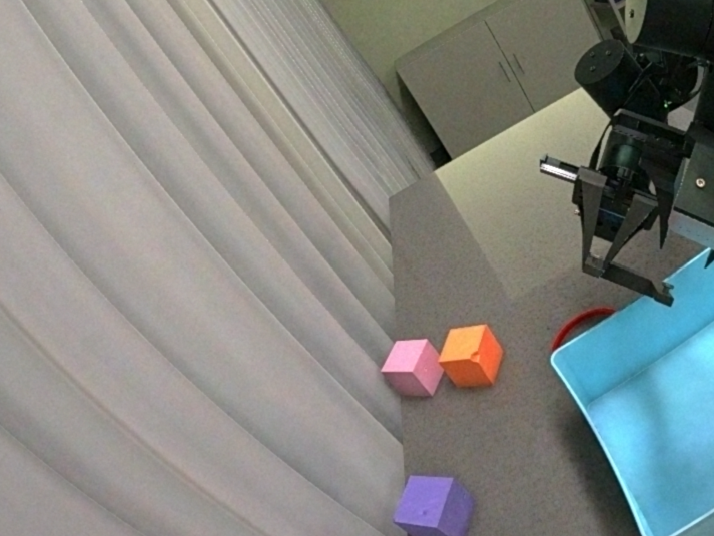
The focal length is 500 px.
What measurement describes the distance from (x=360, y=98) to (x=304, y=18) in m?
0.402

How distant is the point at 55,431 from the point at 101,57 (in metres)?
0.406

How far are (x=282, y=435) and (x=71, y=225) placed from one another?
28.1 cm

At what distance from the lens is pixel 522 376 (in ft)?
2.076

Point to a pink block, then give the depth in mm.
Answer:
(412, 375), 690 mm

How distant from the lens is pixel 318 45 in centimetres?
177.8

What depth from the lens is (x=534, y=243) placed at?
83.3cm

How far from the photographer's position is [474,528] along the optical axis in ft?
1.639

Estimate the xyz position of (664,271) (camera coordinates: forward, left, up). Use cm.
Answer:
(59.8, -42.7, -0.9)

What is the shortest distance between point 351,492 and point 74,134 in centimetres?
46.9

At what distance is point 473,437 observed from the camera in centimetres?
60.5

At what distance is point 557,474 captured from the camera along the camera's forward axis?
490 mm

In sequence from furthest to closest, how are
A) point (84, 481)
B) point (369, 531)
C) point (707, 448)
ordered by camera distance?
1. point (369, 531)
2. point (707, 448)
3. point (84, 481)

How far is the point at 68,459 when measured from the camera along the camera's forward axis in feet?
0.882

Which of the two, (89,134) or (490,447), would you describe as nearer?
(89,134)

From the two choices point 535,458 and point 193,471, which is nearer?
point 193,471

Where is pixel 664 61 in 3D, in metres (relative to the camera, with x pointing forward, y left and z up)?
(0.400, -0.309, 0.204)

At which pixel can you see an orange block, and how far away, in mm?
(477,355), 639 mm

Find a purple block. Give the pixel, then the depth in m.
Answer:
[416,511], 0.495 m

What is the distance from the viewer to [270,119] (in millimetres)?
857
